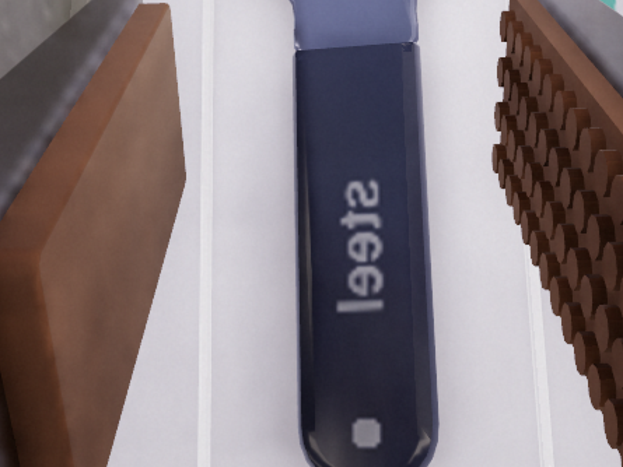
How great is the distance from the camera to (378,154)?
0.393ft

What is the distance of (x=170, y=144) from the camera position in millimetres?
94

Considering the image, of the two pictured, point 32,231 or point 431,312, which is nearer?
point 32,231

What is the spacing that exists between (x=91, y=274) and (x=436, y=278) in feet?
0.222

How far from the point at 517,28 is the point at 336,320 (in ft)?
0.141

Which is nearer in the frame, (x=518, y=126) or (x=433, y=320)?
(x=518, y=126)

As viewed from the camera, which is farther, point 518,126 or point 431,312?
point 431,312

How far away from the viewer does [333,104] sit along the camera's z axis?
4.80 inches

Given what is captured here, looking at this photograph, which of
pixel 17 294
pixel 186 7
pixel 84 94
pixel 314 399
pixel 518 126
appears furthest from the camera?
pixel 186 7

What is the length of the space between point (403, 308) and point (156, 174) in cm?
4.1

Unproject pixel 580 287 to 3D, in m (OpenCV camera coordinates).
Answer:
(0.020, 0.004, 0.070)

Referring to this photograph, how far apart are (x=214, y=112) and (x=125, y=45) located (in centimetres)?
4.9

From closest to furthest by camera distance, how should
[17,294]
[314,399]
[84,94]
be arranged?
[17,294] → [84,94] → [314,399]

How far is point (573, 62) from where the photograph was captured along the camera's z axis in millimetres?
75

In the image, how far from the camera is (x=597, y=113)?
6.7 centimetres

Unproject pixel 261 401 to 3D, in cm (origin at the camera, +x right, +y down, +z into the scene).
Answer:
(-0.6, 2.1, 12.2)

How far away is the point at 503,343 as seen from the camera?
11.9 cm

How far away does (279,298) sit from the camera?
0.407 feet

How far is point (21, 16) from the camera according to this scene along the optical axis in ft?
0.411

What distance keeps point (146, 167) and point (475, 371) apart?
2.19 inches

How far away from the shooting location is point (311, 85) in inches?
4.84

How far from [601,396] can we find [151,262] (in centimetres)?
3.9

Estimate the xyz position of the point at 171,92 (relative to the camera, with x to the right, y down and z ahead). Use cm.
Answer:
(-1.4, -1.4, 9.6)
